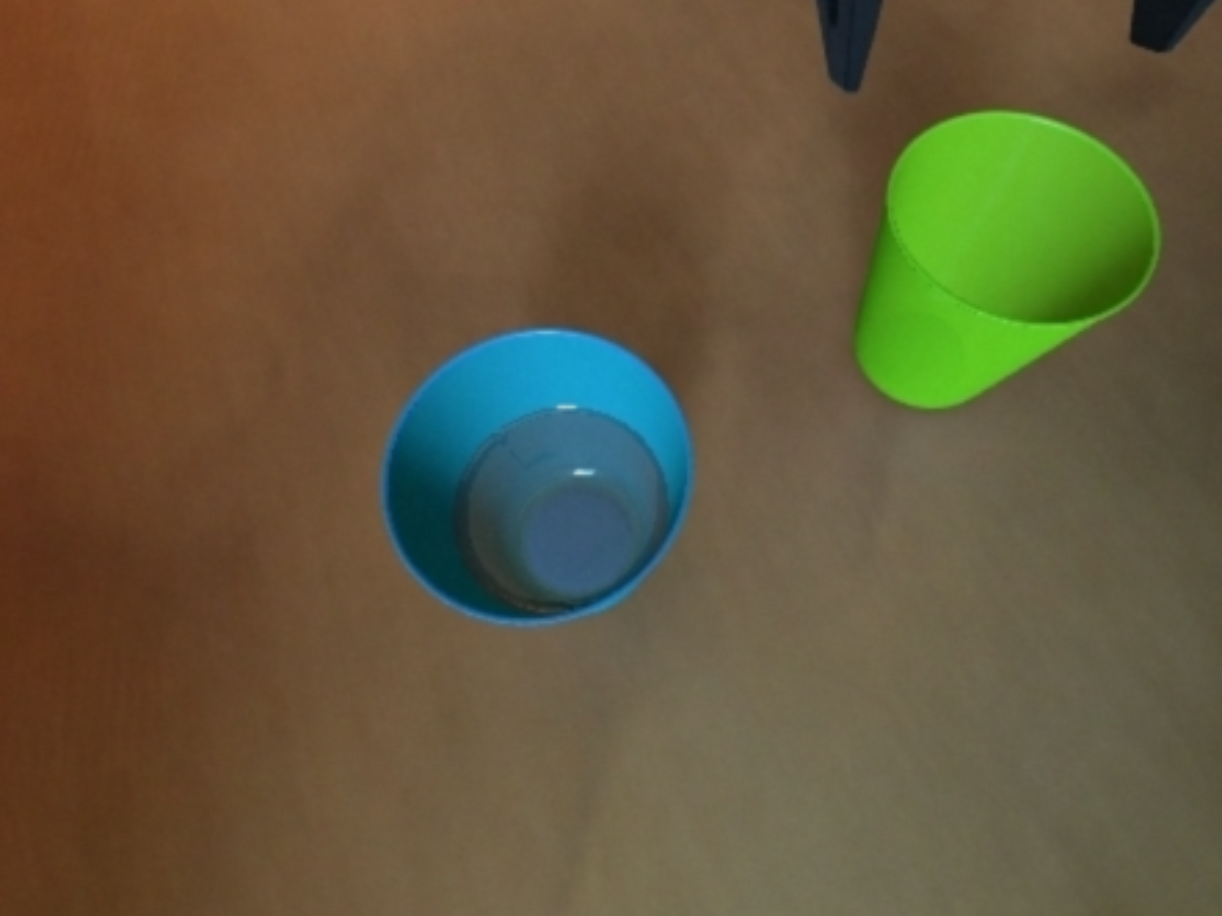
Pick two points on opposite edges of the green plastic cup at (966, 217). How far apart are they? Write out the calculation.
Physical size: about 7.7 cm
Edges: (918, 137), (1046, 350)
Size in pixels = sqrt((1046 - 918)^2 + (350 - 137)^2) = 249 px
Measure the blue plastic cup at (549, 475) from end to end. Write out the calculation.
Physical size: about 7.9 cm
Edges: (384, 475), (692, 475)
Size in pixels = 692 - 384 = 308 px
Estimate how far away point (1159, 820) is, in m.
0.207
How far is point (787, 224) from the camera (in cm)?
29.2
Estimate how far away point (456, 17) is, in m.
0.341
